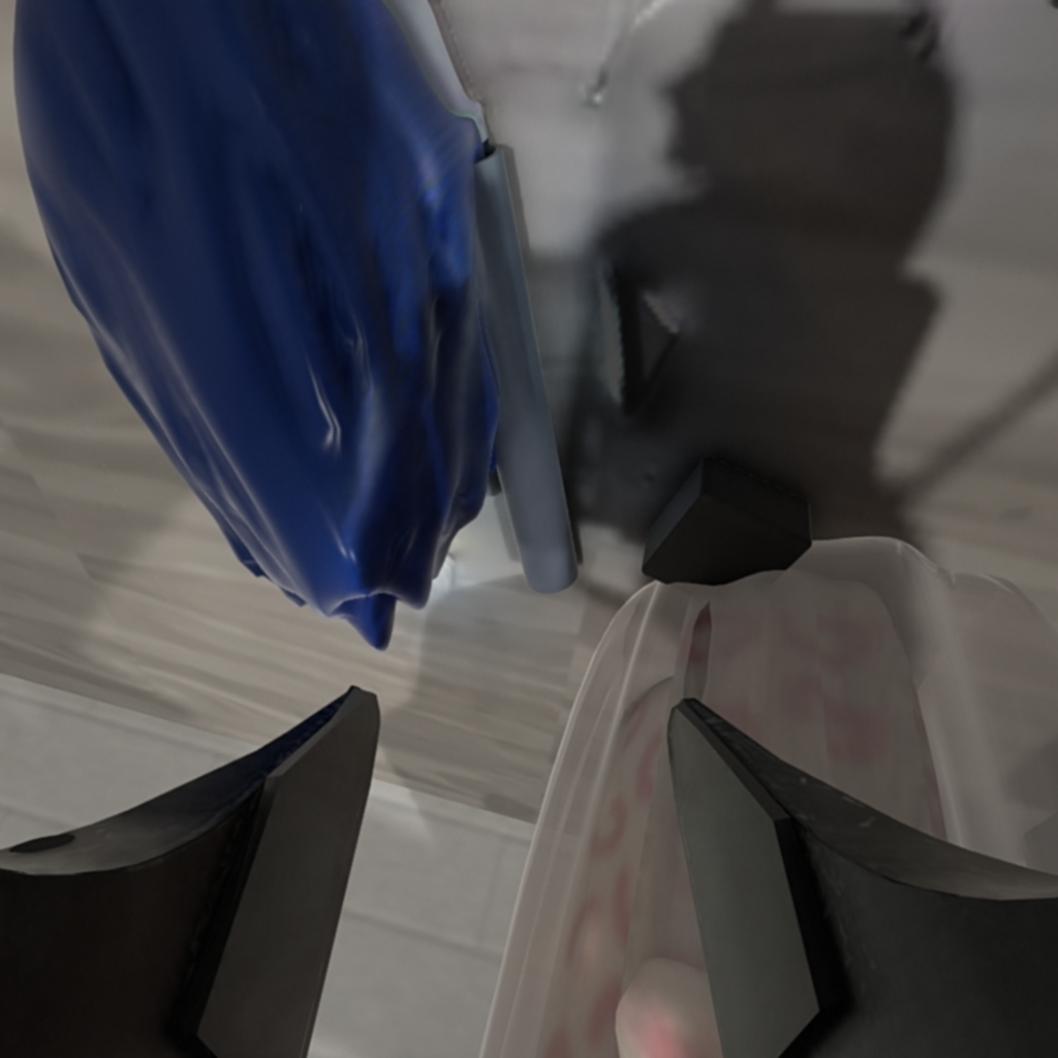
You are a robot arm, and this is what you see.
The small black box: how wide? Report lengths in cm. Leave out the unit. 5.1
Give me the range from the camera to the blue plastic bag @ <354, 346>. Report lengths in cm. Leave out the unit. 14.4
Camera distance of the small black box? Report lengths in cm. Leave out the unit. 24.6
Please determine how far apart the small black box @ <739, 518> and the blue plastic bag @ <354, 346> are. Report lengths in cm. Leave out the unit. 15.4
